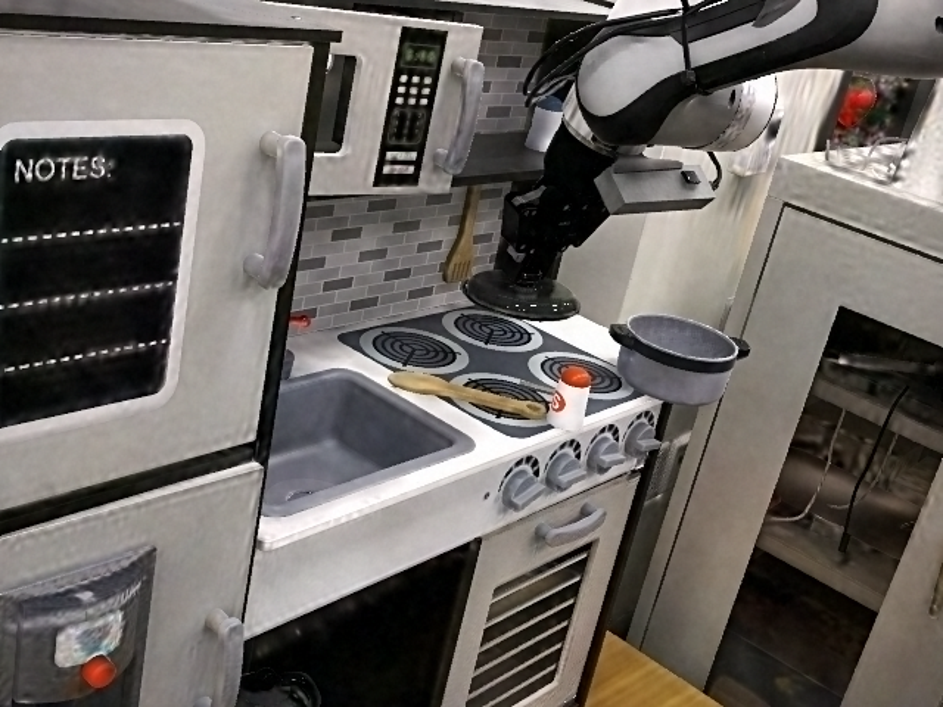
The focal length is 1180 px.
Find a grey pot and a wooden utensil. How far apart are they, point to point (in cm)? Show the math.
Grey pot: pixel (662, 361), depth ≈ 122.4 cm
Wooden utensil: pixel (423, 382), depth ≈ 115.2 cm
Gap in the image plane ≈ 24.6 cm
Depth gap = 122.4 - 115.2 = 7.2 cm
Distance = √(gap in the image plane² + depth gap²) = √(24.6² + 7.2²) = 25.6 cm
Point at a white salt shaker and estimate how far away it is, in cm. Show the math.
Location: (559, 413)
Edges: (563, 429), (575, 366)
Size in the image = √((575 - 563)² + (429 - 366)²) = 64 px
Physical size ≈ 6.2 cm
Depth = focal length × physical size / size in the image = 1180 × 6.2 / 64 = 114.3 cm
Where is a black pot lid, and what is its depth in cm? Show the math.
Location: (492, 298)
Edges: (464, 293), (573, 293)
Size in the image = 573 - 464 = 109 px
Physical size ≈ 11.2 cm
Depth = focal length × physical size / size in the image = 1180 × 11.2 / 109 = 121.2 cm
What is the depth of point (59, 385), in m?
0.673
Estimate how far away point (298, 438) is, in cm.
112.2
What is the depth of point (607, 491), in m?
1.293
